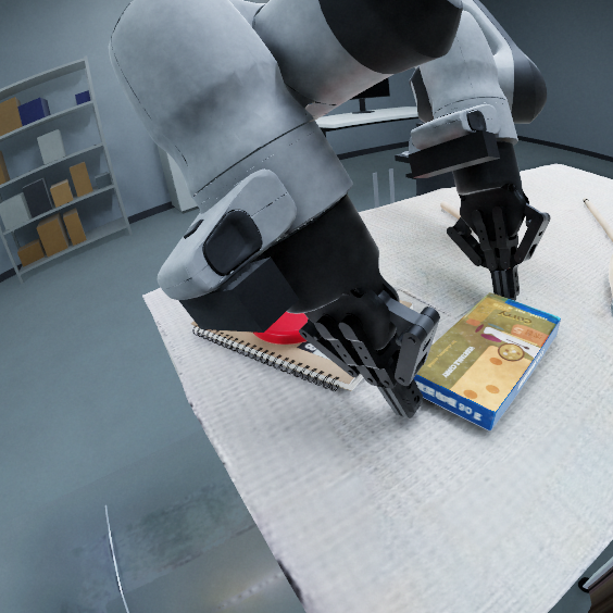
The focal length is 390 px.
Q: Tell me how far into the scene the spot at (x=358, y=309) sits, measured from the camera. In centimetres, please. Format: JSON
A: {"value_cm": 24.0}
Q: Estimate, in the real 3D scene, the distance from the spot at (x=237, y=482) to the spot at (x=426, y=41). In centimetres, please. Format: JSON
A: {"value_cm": 31.6}
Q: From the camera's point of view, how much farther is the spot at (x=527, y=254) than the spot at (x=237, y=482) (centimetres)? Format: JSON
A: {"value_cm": 9.9}
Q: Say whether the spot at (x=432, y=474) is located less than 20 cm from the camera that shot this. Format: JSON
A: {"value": false}
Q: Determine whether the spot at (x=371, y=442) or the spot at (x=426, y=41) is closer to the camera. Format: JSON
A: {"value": "spot at (x=426, y=41)"}
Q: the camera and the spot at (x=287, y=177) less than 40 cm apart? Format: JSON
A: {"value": true}
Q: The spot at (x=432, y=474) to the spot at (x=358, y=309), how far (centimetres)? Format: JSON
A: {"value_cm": 13.2}
